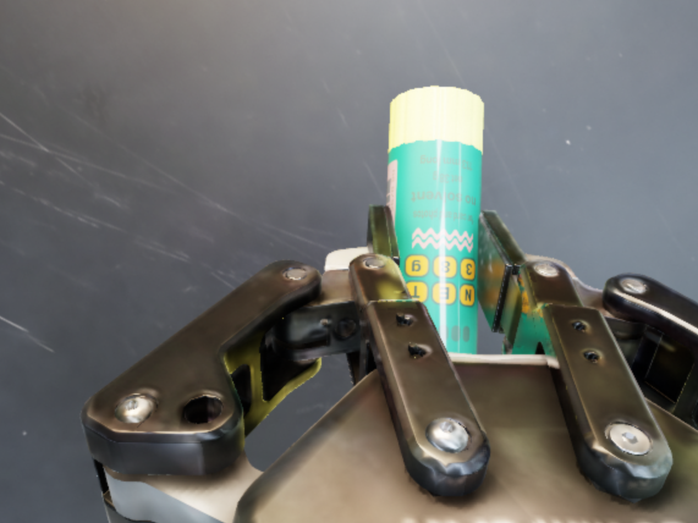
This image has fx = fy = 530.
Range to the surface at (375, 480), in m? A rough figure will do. 0.07
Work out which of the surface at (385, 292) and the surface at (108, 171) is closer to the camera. surface at (385, 292)
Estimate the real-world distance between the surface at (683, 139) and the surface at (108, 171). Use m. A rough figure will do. 0.31
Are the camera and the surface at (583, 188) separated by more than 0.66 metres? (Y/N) N
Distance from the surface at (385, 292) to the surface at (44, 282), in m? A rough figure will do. 0.26
